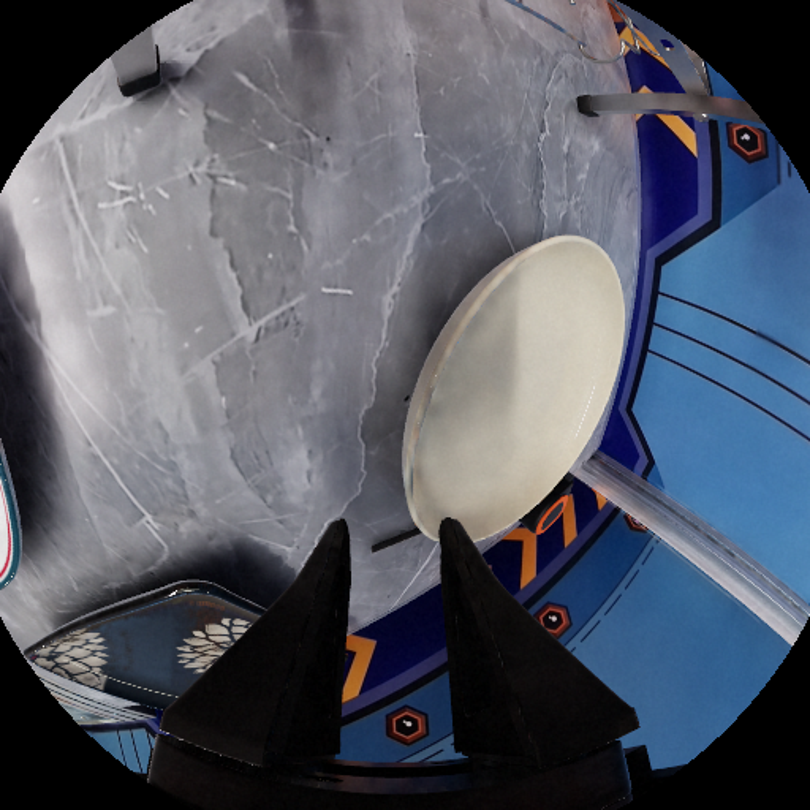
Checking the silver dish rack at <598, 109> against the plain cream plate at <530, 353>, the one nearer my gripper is the plain cream plate.
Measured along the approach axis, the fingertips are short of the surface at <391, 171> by 0.059 m.
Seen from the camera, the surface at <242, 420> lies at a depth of 0.107 m.
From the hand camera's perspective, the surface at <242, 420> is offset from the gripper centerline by 0.027 m up.
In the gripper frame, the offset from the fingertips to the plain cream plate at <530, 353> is 0.079 m right, 0.026 m up and 0.101 m forward.
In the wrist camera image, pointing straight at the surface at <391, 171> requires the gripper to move up.
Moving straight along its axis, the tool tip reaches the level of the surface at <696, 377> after 0.159 m.
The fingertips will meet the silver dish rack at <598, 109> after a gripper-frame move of 0.122 m right, 0.189 m up and 0.111 m forward.
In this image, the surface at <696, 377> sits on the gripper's right.
